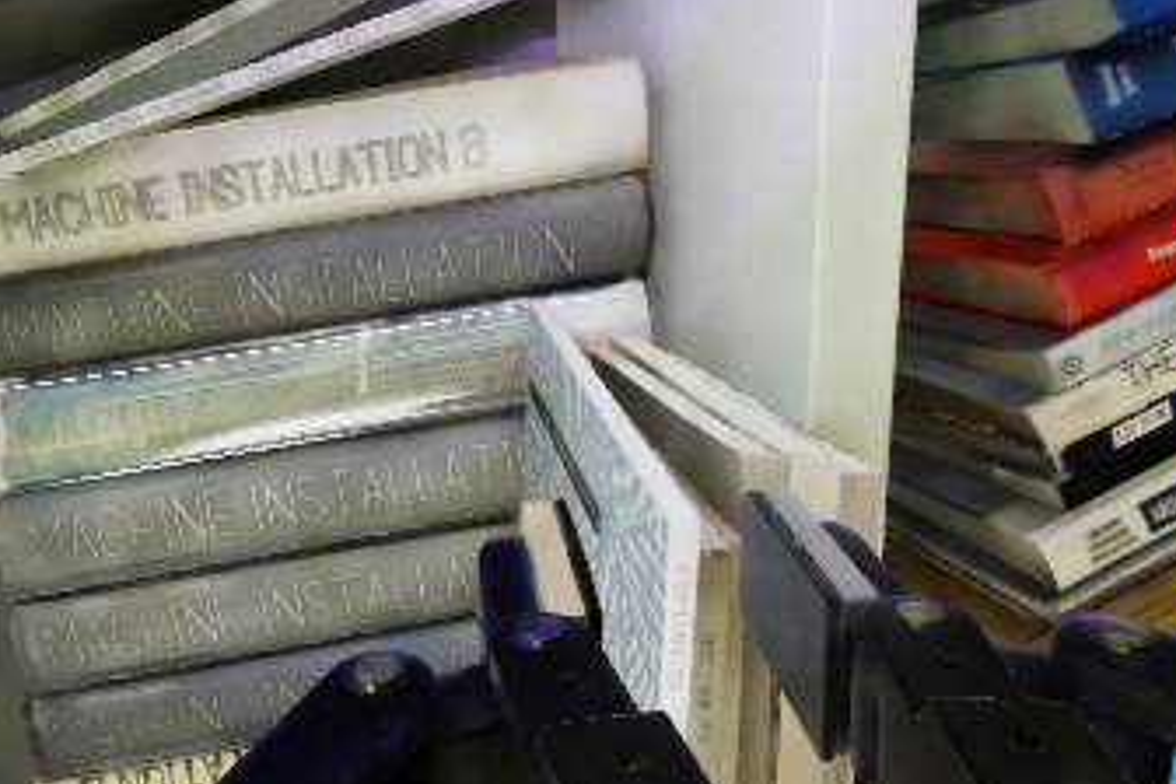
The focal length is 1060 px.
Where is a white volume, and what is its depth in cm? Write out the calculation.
Location: (572, 117)
Edge pixels: (295, 101), (315, 223)
Size in the image = sqrt((315 - 295)**2 + (223 - 101)**2) = 124 px
Actual size ~ 4.4 cm
Depth = focal length * actual size / size in the image = 1060 * 4.4 / 124 = 37.6 cm
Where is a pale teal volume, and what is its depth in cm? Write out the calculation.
Location: (397, 358)
Edge pixels: (305, 332), (320, 440)
Size in the image = sqrt((320 - 305)**2 + (440 - 332)**2) = 109 px
Actual size ~ 4.1 cm
Depth = focal length * actual size / size in the image = 1060 * 4.1 / 109 = 39.9 cm
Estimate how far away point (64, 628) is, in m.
0.416
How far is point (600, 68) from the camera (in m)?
0.391
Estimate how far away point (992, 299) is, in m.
0.491
